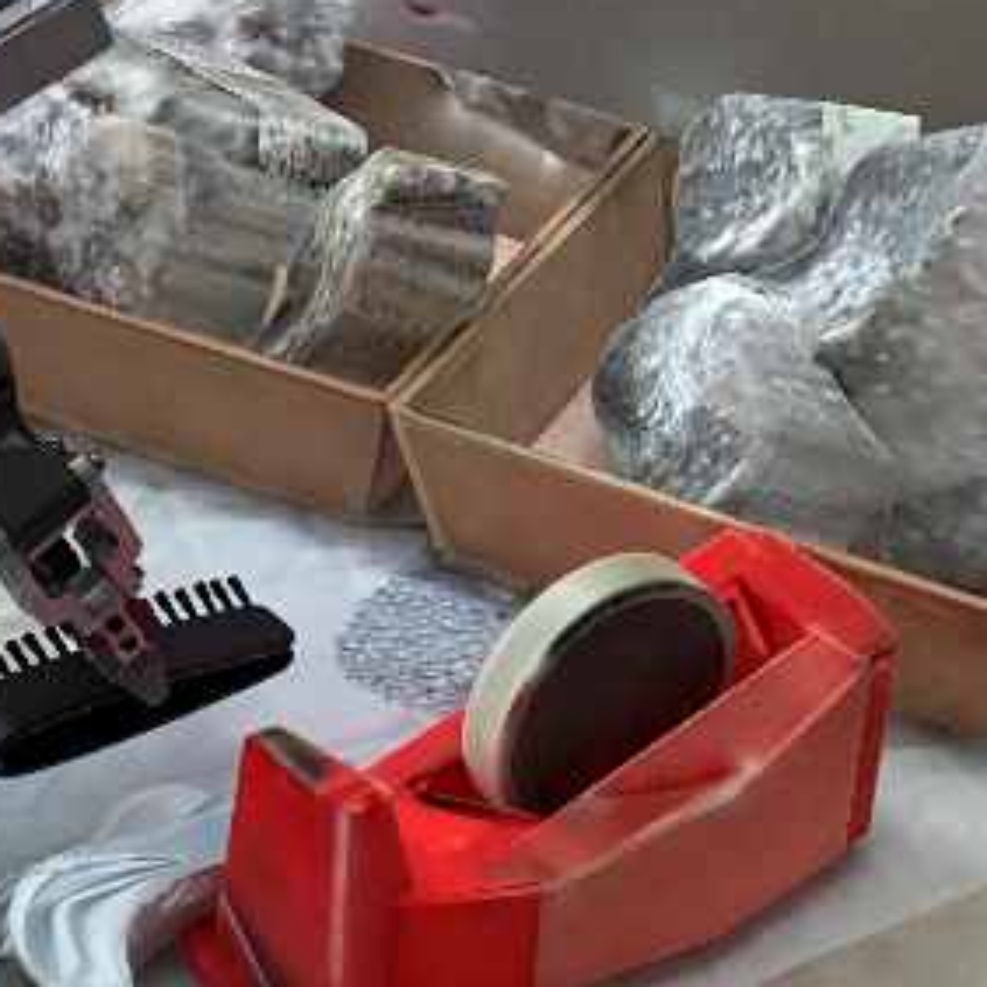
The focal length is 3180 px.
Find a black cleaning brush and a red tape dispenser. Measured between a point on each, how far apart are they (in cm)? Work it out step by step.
Black cleaning brush: pixel (82, 712), depth ≈ 95.6 cm
Red tape dispenser: pixel (474, 890), depth ≈ 91.5 cm
Difference across the image ≈ 13.2 cm
Depth difference = 95.6 - 91.5 = 4.1 cm
Total distance = √(difference across the image² + depth difference²) = √(13.2² + 4.1²) = 13.8 cm
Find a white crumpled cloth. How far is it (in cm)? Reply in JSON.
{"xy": [40, 943], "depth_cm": 90.7}
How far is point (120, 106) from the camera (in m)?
1.126
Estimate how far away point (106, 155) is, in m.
1.121
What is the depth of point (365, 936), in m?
0.904
